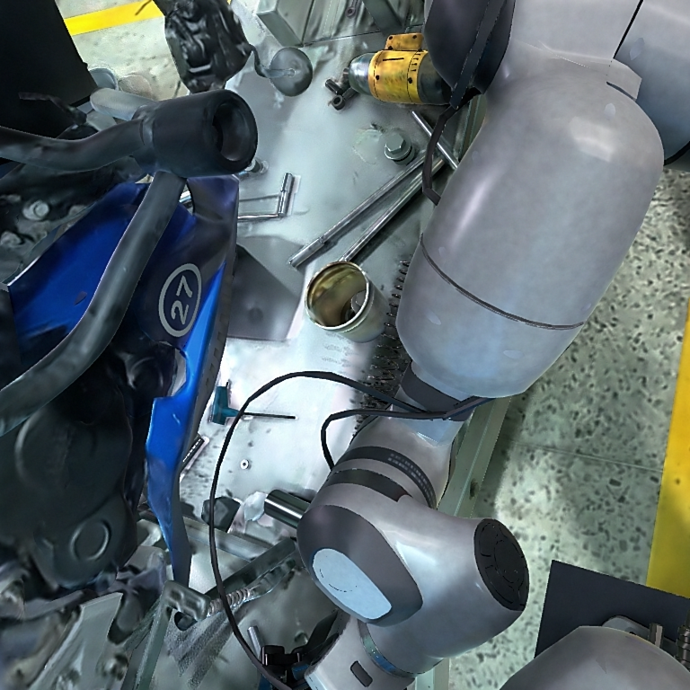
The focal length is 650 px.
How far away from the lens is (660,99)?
0.35m

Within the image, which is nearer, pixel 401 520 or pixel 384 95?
pixel 401 520

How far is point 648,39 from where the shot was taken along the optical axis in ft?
1.10

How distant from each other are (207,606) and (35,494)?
16.5 centimetres

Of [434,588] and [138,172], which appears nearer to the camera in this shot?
[434,588]

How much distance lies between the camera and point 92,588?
1.899ft

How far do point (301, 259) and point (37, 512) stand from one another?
1.790 ft

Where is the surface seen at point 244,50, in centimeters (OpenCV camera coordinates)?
(-11.2, -32.8, 72.9)

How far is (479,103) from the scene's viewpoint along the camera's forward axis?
911 mm

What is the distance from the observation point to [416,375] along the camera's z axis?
535 millimetres

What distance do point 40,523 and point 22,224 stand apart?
0.25 metres

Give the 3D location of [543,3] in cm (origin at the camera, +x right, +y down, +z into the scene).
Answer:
(10.3, -17.7, 33.8)

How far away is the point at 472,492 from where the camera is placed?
1139 mm

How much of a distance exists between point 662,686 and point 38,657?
44.7 cm

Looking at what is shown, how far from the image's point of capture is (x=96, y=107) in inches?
20.88

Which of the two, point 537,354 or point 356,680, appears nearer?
point 537,354

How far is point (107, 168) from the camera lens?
527 mm
